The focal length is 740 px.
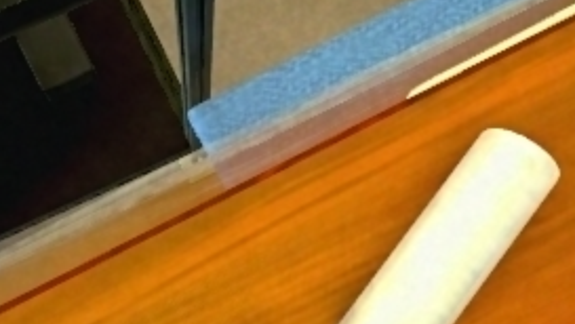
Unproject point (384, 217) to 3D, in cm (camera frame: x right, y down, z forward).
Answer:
(3.5, 2.1, 27.5)

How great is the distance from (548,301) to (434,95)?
0.085 meters

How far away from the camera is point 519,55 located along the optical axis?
29.5 cm

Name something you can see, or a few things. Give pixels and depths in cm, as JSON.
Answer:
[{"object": "long wooden cylinder", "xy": [481, 203], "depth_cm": 25.0}]

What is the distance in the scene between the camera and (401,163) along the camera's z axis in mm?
280

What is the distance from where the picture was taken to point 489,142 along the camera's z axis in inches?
10.28

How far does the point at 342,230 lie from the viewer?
27.2 cm

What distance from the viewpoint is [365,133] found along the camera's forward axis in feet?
0.922

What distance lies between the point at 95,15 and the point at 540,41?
61.9cm

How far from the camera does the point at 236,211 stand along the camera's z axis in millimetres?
269

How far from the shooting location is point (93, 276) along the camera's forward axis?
25.8 centimetres

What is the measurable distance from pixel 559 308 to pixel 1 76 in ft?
2.222

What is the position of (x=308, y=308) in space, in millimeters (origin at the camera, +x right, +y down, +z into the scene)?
(7, 53, 265)

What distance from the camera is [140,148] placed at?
0.794m
